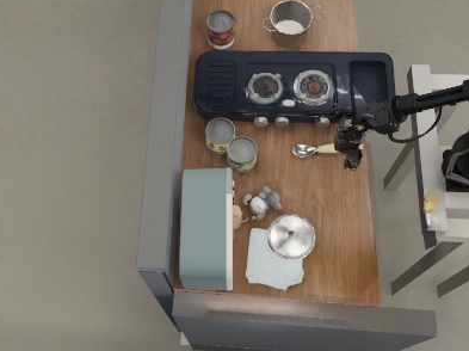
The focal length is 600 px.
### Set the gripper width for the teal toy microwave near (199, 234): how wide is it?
0.10m

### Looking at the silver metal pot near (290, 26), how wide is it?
0.10m

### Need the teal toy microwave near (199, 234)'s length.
0.23m

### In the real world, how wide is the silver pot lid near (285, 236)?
0.10m

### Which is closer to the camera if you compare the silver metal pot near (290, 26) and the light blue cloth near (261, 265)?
The light blue cloth

